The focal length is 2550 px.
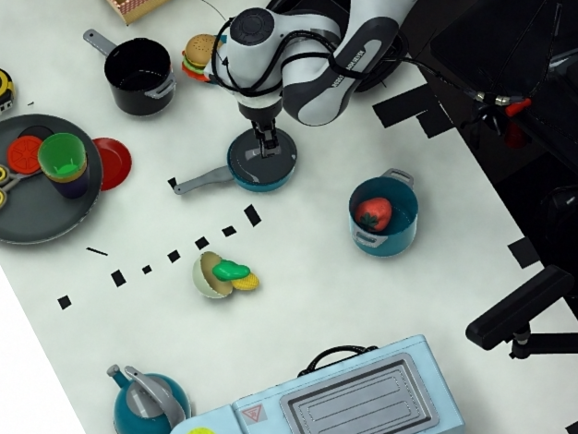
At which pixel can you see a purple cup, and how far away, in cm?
[78, 184], 419.3 cm

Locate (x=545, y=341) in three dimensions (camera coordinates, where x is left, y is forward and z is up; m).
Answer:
(-0.377, 3.756, -0.183)

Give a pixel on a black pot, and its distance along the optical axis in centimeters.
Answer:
(143, 78), 437.5 centimeters

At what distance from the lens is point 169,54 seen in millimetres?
4402

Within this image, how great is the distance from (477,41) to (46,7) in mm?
756

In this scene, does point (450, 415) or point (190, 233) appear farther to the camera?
point (190, 233)

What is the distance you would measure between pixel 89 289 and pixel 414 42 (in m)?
1.344

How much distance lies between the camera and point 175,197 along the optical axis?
13.979ft

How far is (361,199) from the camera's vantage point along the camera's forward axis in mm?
4210

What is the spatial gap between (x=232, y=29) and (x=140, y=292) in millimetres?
503

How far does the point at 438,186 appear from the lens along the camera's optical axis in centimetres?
425.7

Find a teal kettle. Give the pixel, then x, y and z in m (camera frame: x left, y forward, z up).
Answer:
(174,404), at (0.177, 3.952, -0.292)

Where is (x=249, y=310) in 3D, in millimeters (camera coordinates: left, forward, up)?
(64, 4151, -153)

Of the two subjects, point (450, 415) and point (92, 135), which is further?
point (92, 135)

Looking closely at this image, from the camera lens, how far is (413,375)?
3858 millimetres

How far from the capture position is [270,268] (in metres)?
4.189

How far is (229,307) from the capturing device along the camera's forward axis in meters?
4.155

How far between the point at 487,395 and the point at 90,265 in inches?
27.08

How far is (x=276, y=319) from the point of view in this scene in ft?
13.587
